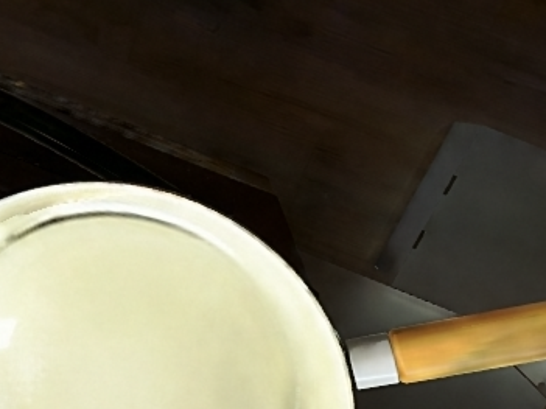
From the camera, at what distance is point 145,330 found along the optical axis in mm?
400

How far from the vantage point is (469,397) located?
800 millimetres

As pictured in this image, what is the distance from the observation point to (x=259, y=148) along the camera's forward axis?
130.8cm

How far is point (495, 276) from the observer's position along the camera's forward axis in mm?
1228

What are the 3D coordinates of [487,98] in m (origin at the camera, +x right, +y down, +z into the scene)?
(0.353, -0.174, 1.322)

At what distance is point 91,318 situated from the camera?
39.5 centimetres

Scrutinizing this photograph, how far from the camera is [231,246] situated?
1.293 ft

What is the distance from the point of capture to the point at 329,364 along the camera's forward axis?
1.286 ft

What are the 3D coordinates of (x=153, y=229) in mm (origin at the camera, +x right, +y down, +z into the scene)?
(-74, 15, 392)

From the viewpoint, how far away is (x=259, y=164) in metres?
1.312

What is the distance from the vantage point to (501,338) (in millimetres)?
363
